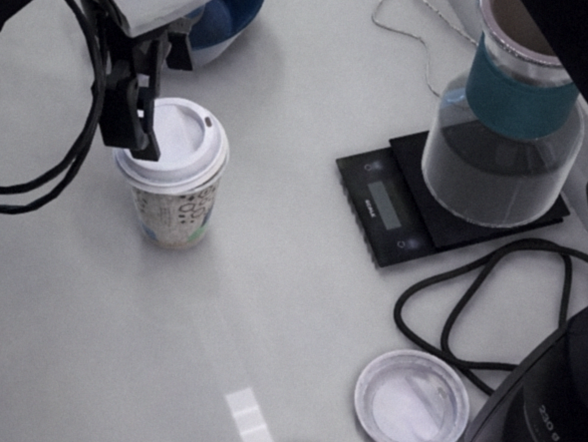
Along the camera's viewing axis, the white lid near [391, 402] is 100.6 centimetres out.
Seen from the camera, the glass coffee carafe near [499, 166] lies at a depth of 100.5 centimetres.
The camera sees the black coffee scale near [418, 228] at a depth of 108.3 centimetres.
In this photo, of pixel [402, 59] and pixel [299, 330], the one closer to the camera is pixel [299, 330].
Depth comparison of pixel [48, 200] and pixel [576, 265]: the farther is pixel [576, 265].
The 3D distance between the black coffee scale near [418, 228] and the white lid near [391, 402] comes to 16.4 centimetres.
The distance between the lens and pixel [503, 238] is 110.4 centimetres.
